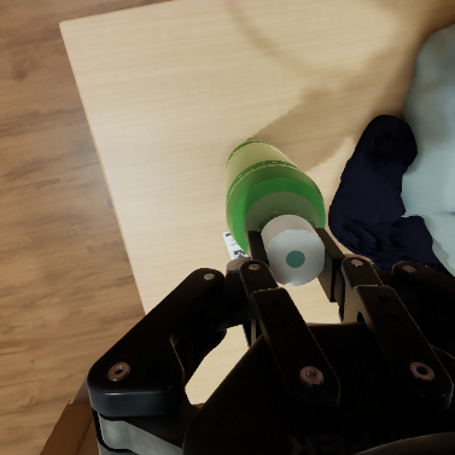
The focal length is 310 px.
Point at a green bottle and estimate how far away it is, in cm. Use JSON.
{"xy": [279, 188], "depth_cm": 17.8}
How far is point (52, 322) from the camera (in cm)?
90.4
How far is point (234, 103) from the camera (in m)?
0.329
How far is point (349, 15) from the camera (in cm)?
31.0
